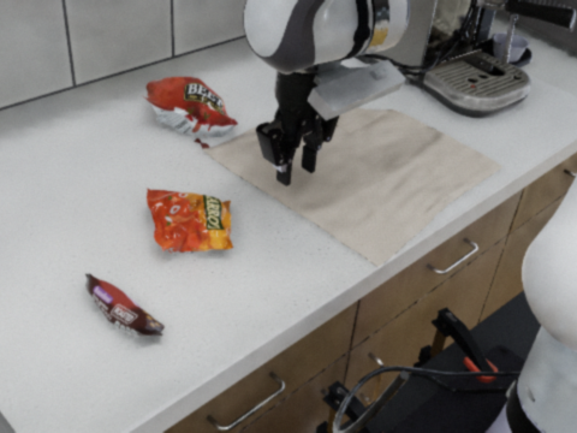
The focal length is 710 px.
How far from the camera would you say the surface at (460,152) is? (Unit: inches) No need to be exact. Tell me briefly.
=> About 45 inches from the camera.
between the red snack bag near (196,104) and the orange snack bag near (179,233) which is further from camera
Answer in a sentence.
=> That's the red snack bag.
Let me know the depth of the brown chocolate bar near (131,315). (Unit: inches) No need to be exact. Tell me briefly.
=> Roughly 31 inches.
